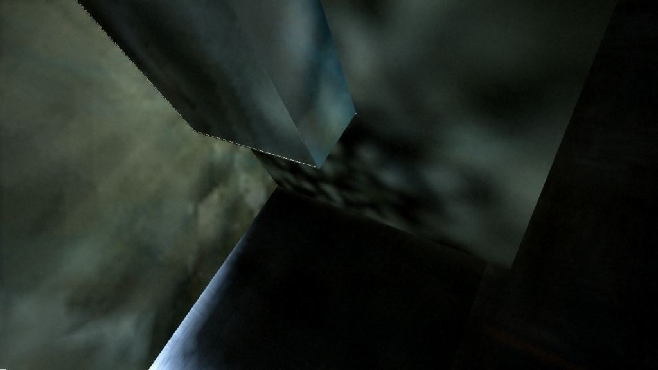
Distance of point (66, 268) from the lens in metres?
1.31 metres.
Tell me how far into the scene point (443, 177) sits, measured from the camera. [metres]
1.20 metres.
What distance separates point (488, 363) from the camera in metres?
1.34 metres.
Looking at this photo, what's the depth of point (33, 195) in metres?
1.16 metres.
